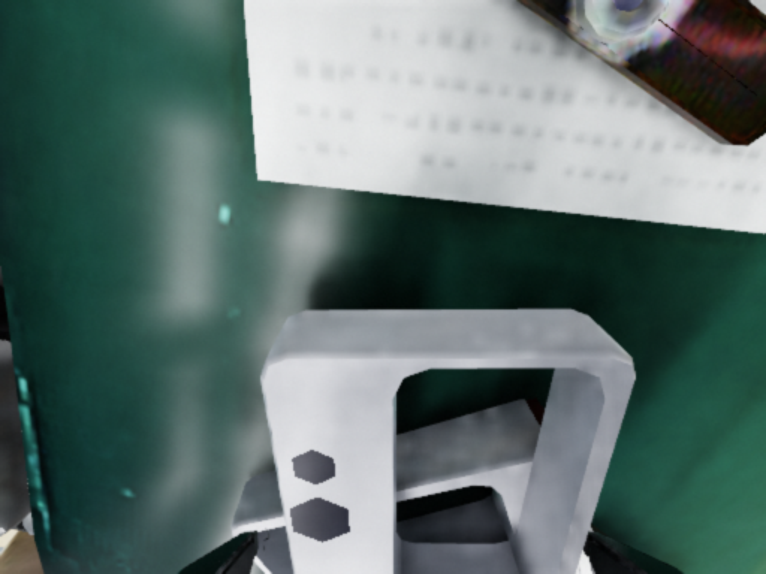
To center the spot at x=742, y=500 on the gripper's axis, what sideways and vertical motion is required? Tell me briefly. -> Shift 0.127 metres to the right and 0.024 metres down.
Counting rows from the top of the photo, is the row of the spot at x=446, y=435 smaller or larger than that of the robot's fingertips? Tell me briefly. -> The row number is smaller for the spot at x=446, y=435.
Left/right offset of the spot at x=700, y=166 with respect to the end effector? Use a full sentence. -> The left/right gap between the gripper fingers and the spot at x=700, y=166 measures 0.063 metres to the right.
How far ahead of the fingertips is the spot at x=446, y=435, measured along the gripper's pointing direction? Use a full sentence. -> Projected onto the approach axis, the distance from the fingertips to the spot at x=446, y=435 comes to 0.020 metres.
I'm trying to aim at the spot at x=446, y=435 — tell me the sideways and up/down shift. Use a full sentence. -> Along its own axes, the gripper should go toward the spot at x=446, y=435 by 0.010 metres to the right and 0.015 metres up.
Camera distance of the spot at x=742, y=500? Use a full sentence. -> The spot at x=742, y=500 has a depth from the camera of 0.134 metres.
